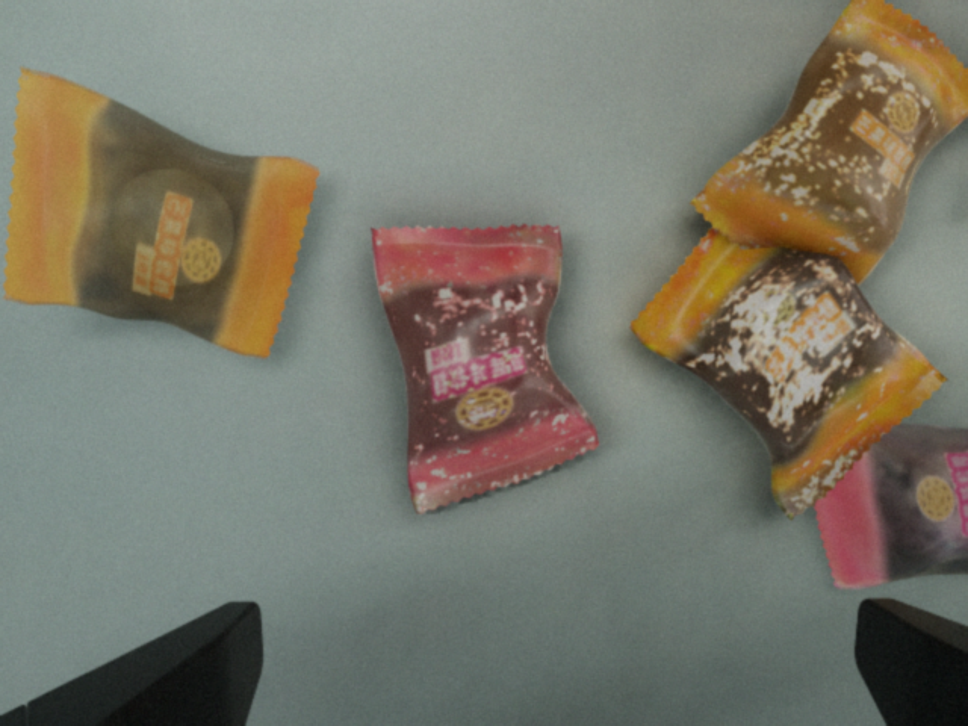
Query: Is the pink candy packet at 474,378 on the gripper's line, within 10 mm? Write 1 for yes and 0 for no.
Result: 0
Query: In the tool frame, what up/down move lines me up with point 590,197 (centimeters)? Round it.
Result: Go 7 cm up.
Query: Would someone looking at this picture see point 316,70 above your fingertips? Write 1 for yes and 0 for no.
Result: 1.
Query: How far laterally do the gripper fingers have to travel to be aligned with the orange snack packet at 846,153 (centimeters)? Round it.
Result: Looks like 8 cm to the right.
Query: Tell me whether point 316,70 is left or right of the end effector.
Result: left
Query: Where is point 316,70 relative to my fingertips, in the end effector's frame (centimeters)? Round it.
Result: Move the gripper 6 cm to the left, 10 cm up and 11 cm forward.
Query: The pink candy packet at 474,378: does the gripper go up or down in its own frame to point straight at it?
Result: It's up in the gripper's frame.
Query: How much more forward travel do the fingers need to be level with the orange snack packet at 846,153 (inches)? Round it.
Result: Roughly 3 in.
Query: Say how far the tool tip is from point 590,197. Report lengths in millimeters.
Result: Distance is 131 mm.
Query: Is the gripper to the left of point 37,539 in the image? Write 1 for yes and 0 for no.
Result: 0
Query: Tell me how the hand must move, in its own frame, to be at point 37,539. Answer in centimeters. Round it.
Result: The TCP reaches point 37,539 after a tool-frame translation of 14 cm to the left, 3 cm down and 10 cm forward.
